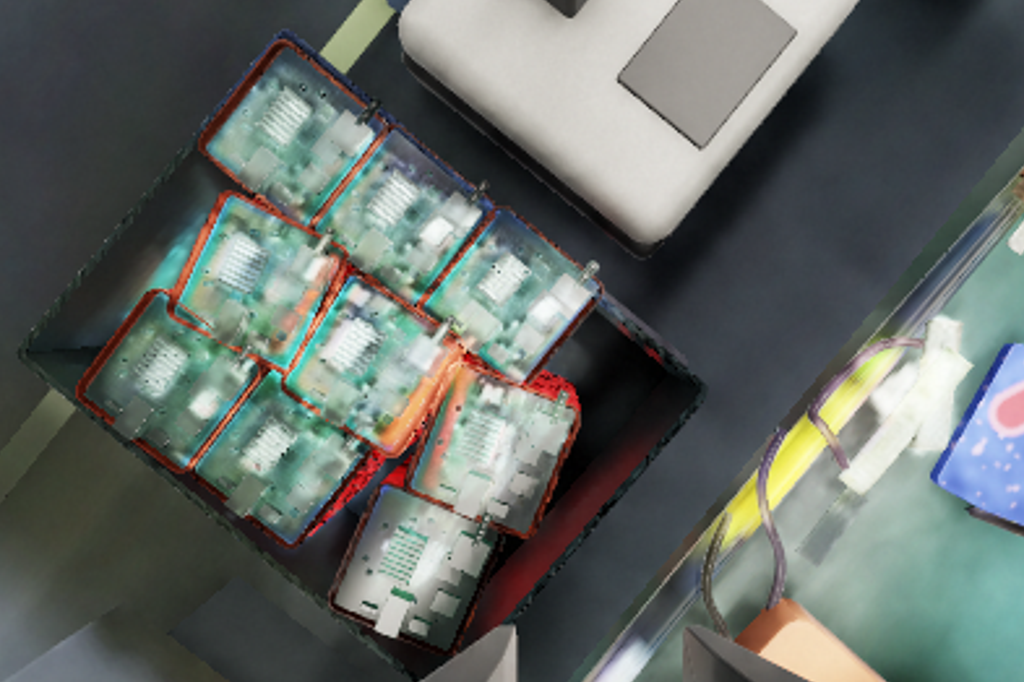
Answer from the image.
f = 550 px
1. How wide is the circuit board at pixel (282, 269) from the gripper's point of view? Answer in a sentence.
That'd be about 11.3 cm.
2. What depth would a depth sensor at the camera report for the circuit board at pixel (282, 269)? Answer in a sentence.
The camera is 49.7 cm from the circuit board at pixel (282, 269).
